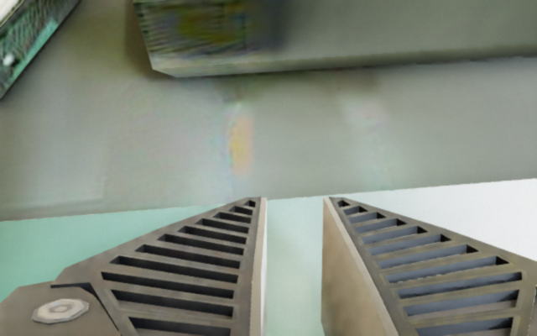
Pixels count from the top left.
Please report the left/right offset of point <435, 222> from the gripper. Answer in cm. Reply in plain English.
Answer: Approximately 4.4cm to the right.
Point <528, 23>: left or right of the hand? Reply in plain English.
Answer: Right!
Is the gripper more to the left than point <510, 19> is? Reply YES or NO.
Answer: YES.
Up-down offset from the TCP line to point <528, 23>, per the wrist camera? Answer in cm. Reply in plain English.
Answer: Approximately 5.5cm up.
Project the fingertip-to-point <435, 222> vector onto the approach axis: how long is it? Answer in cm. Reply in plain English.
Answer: 4.4cm in the pointing direction.
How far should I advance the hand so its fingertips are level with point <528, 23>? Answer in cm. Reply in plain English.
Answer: 6.8cm in the pointing direction.
